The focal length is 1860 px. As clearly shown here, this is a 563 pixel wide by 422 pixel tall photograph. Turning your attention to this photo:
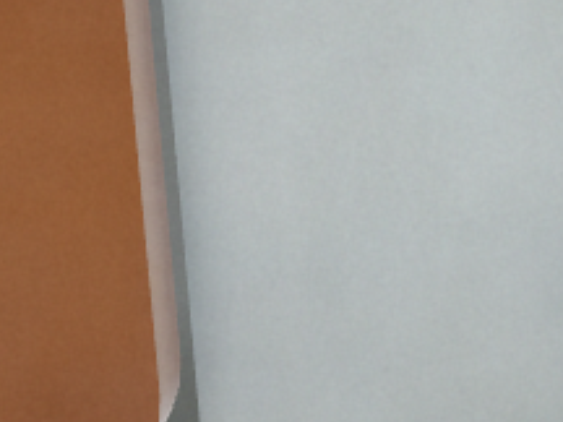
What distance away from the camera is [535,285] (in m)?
0.094

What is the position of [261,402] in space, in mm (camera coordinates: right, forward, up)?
(-1, 97, -10)

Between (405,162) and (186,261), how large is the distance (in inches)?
0.49

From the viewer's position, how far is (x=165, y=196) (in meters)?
0.097

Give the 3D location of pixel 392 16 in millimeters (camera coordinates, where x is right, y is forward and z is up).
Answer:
(5, 92, 10)

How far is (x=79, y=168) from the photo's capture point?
3.53 inches

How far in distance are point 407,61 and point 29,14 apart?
0.062 feet

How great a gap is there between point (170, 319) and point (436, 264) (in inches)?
0.55

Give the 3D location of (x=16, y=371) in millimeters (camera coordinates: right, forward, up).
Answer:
(-13, 92, -8)

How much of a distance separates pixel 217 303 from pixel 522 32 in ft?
0.068

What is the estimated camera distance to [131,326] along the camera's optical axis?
3.59 inches

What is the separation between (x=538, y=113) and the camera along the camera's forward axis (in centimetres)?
9.3

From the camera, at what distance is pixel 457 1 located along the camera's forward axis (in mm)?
92

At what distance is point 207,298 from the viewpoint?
9.6cm

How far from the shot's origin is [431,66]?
0.304 ft

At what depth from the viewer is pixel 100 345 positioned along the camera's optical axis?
0.300 ft
